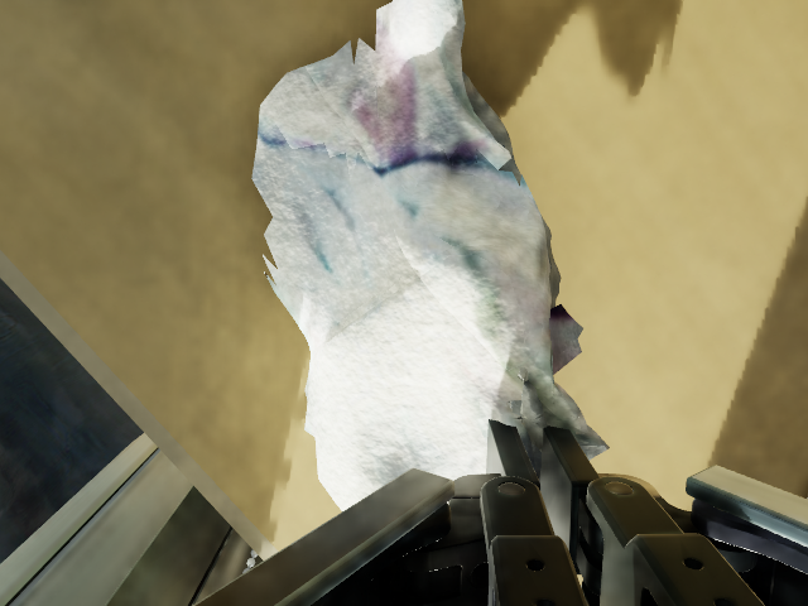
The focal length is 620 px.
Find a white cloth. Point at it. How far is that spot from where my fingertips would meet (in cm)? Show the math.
Where the fingertips would meet: pixel (523, 453), depth ≈ 16.8 cm
White cloth: pixel (383, 241), depth ≈ 17.5 cm
Ahead = object depth - fingertip depth = 17.5 - 16.8 = 0.7 cm
Right of the fingertips ≈ -3.8 cm
Down from the fingertips ≈ -5.8 cm
Distance = sqrt(ahead^2 + right^2 + down^2) = sqrt(0.7^2 + (-3.8)^2 + (-5.8)^2) = 7.0 cm
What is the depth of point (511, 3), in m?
0.213
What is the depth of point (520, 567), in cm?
9.2
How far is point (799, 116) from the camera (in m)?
0.219
